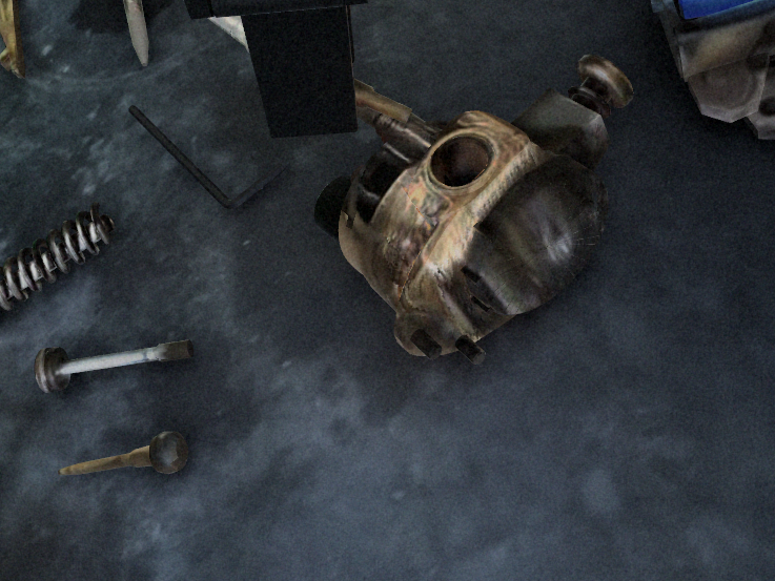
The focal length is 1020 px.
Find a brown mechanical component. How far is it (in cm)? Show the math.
Location: (425, 200)
Opposite edges: (343, 252), (607, 191)
Apparent size = sqrt((607 - 343)^2 + (252 - 191)^2) = 271 px
Actual size: about 7.5 cm
Depth = focal length * actual size / apparent size = 1020 * 7.5 / 271 = 28.2 cm
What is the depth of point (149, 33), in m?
0.44
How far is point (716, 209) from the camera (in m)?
0.29
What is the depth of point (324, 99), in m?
0.25
